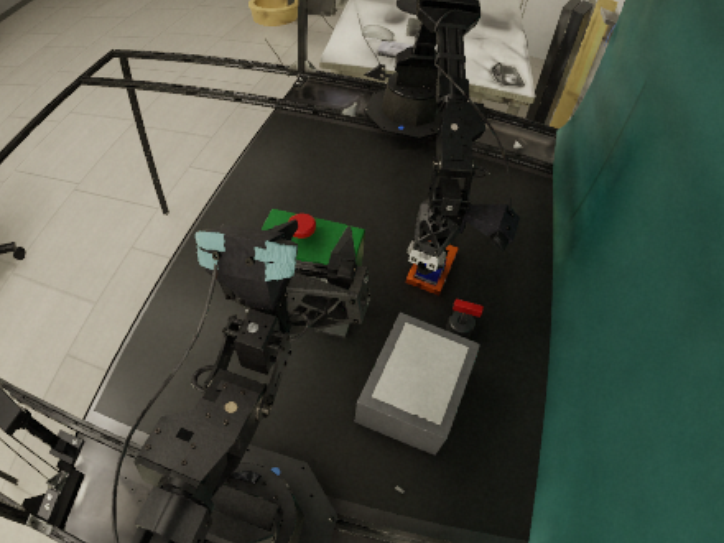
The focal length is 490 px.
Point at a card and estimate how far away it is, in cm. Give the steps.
Pixel: (408, 385)
Opposite edges: (388, 359), (455, 386)
Size in pixels = √((455 - 388)² + (386 - 359)²) = 72 px
Real size ≈ 10.1 cm
Depth = focal length · real size / size in pixels = 490 · 10.1 / 72 = 68.7 cm
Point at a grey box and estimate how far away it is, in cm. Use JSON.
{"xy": [408, 423], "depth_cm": 63.6}
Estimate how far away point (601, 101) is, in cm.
92.2
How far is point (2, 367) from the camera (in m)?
1.38
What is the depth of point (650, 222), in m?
0.59
